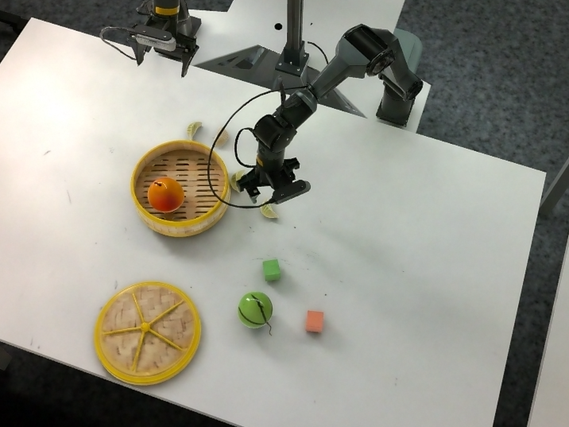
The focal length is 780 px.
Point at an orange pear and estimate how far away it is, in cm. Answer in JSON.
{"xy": [166, 188], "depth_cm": 169.2}
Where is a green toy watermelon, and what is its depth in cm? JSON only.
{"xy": [258, 307], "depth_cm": 160.9}
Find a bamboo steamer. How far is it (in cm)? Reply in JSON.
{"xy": [187, 147], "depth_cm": 183.0}
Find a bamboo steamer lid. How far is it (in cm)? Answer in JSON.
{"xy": [168, 332], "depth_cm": 162.0}
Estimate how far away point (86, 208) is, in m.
1.78
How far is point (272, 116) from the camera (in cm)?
152.7
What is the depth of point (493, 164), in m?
1.89
